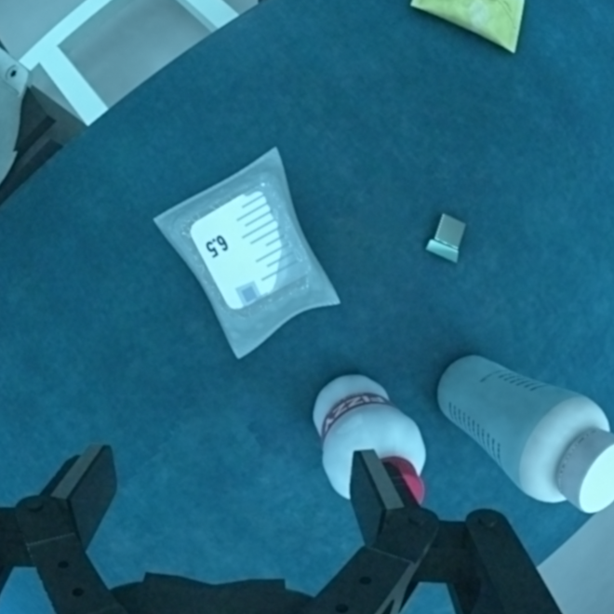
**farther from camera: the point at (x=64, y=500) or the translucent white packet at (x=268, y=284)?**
translucent white packet at (x=268, y=284)

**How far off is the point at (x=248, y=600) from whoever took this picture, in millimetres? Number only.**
71

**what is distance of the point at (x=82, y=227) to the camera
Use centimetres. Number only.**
30.9

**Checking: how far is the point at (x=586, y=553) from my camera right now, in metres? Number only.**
1.256

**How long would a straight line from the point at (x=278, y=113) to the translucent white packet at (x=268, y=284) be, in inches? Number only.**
5.7

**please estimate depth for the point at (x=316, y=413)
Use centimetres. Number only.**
31.0

